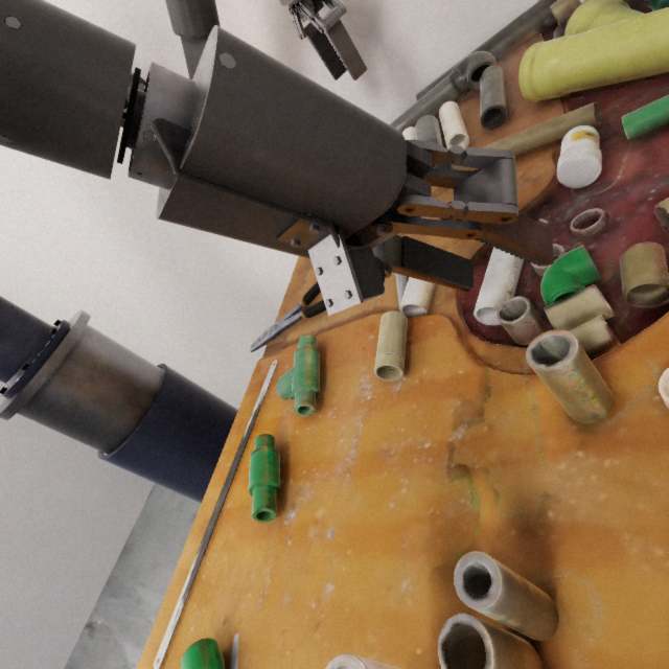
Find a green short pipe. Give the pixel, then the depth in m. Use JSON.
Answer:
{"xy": [653, 115], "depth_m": 0.337}

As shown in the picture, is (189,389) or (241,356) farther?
(241,356)

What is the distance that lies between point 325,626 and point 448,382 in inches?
7.24

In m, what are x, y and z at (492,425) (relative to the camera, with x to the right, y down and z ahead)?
(0.103, 0.059, 0.273)

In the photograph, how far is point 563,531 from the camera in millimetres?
212

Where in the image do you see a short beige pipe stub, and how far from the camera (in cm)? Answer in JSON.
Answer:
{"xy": [638, 268], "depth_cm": 25.9}

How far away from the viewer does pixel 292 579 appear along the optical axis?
31.0cm

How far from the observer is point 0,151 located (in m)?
1.056

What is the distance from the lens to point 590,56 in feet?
1.290

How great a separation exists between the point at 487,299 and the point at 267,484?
0.239 metres

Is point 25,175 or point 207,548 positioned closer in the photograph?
point 207,548

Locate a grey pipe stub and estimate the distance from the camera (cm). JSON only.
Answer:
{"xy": [471, 585], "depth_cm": 17.7}

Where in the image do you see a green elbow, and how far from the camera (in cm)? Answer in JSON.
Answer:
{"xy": [563, 275], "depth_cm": 29.2}

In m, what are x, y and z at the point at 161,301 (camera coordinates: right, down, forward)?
(-0.586, -0.112, 1.427)

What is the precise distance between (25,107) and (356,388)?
30.9 centimetres

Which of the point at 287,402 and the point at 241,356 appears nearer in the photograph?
the point at 287,402

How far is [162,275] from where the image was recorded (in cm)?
131.1

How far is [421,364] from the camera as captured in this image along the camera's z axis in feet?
1.148

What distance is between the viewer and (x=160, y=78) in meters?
0.146

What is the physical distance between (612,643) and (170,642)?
0.341 m

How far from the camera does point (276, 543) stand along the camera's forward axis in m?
0.343
